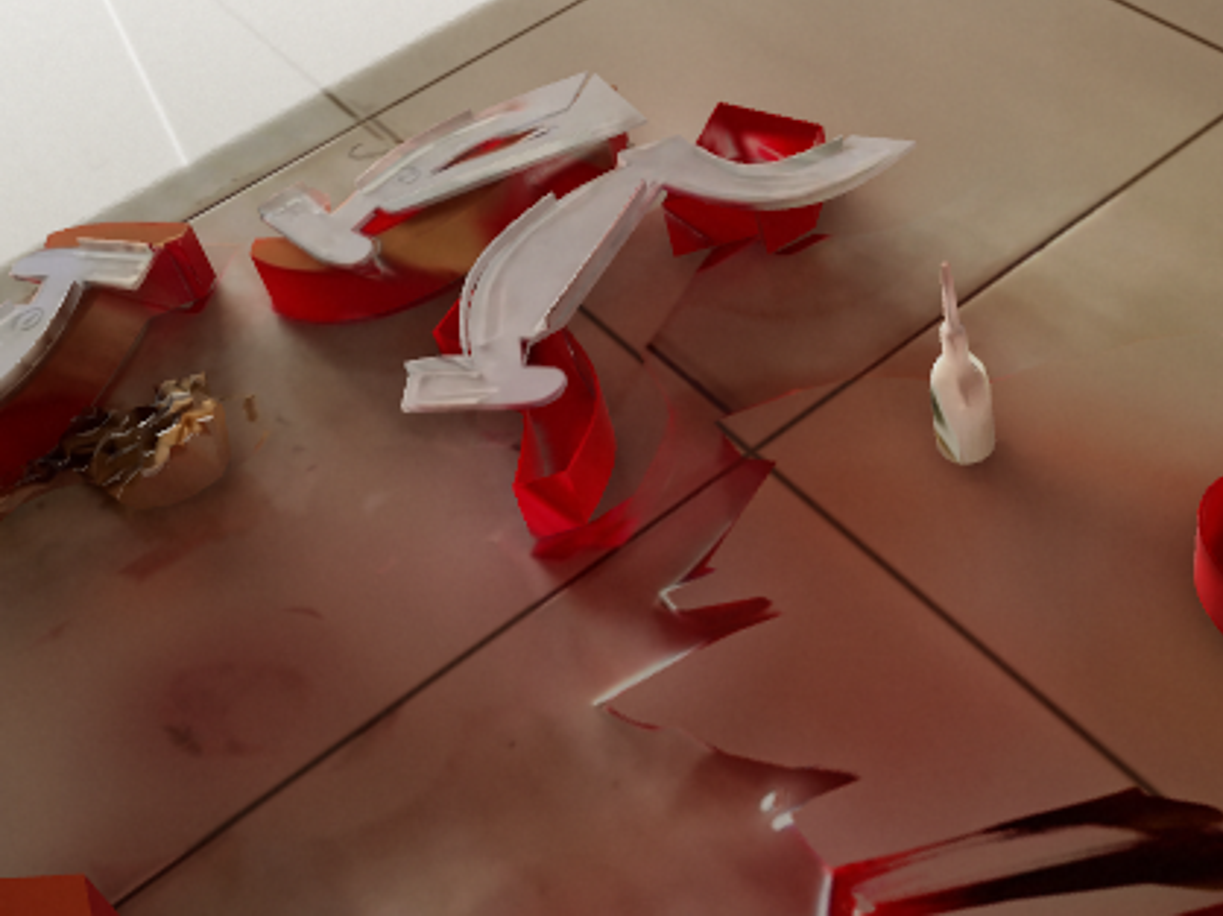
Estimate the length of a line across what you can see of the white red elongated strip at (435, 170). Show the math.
Real span ≈ 21.1 cm
Opposite edges: (291, 242), (607, 85)
Span in pixels = √((607 − 291)² + (242 − 85)²) = 353 px
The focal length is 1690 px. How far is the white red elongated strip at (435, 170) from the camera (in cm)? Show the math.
Distance from the camera = focal length × real span ÷ span in pixels = 1690 × 21.1 ÷ 353 = 101.0 cm
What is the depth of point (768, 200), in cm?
92.7
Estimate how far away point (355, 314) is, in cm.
97.4
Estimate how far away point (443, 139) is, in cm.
101.3
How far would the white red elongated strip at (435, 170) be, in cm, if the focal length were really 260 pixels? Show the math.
Distance from the camera = focal length × real span ÷ span in pixels = 260 × 21.1 ÷ 353 = 15.5 cm
